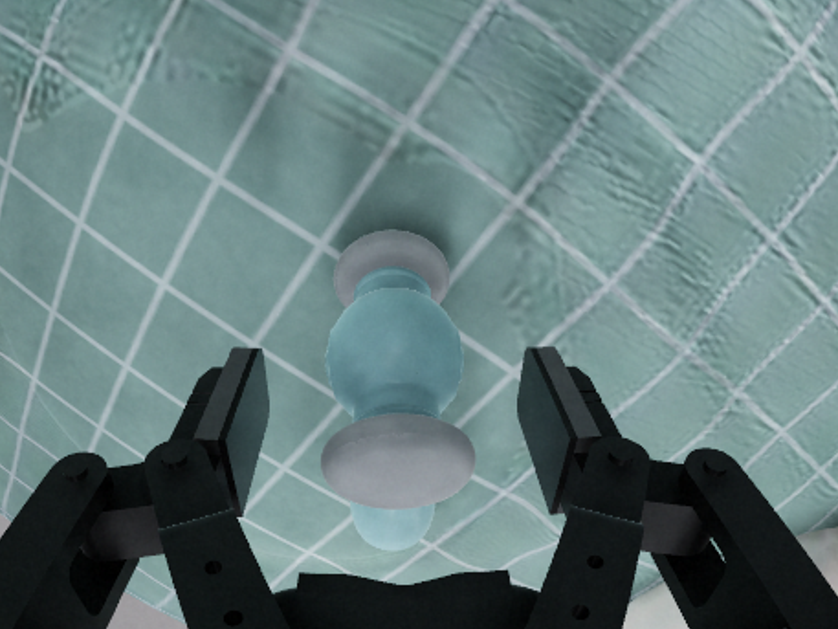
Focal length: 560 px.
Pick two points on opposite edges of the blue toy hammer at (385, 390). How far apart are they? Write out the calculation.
Physical size ≈ 3.1 cm
Opposite edges: (335, 396), (459, 382)
Size in the image = √((459 − 335)² + (396 − 382)²) = 125 px
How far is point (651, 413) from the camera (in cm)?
17.8
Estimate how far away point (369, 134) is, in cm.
15.6
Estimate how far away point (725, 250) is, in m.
0.155
